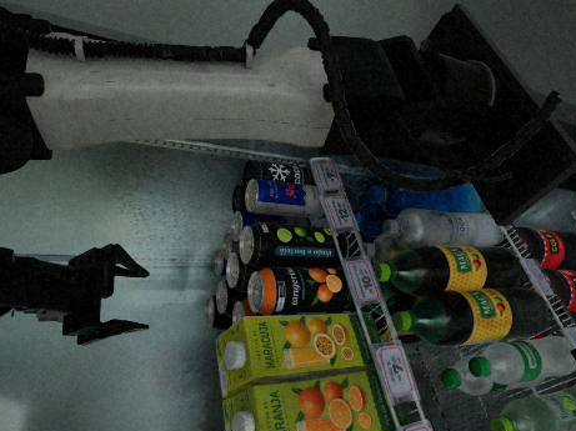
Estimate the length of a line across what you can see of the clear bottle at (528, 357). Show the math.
True size ≈ 6.0 cm
Opposite edges: (525, 339), (532, 379)
Apparent size = √((532 - 525)² + (379 - 339)²) = 41 px
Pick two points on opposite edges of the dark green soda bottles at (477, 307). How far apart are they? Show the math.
True size ≈ 8.7 cm
Opposite edges: (476, 288), (480, 343)
Apparent size = √((480 - 476)² + (343 - 288)²) = 55 px
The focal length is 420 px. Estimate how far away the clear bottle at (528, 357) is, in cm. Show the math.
Distance = focal length × true size / apparent size = 420 × 6.0 / 41 = 61.5 cm
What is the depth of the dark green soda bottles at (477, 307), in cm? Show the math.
Distance = focal length × true size / apparent size = 420 × 8.7 / 55 = 66.4 cm
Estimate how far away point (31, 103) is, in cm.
24.8
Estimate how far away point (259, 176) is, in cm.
66.8
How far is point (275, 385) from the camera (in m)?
0.467
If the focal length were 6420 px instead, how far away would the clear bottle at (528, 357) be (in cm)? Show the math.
Distance = focal length × true size / apparent size = 6420 × 6.0 / 41 = 939.5 cm
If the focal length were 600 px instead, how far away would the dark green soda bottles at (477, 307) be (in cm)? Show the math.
Distance = focal length × true size / apparent size = 600 × 8.7 / 55 = 94.9 cm
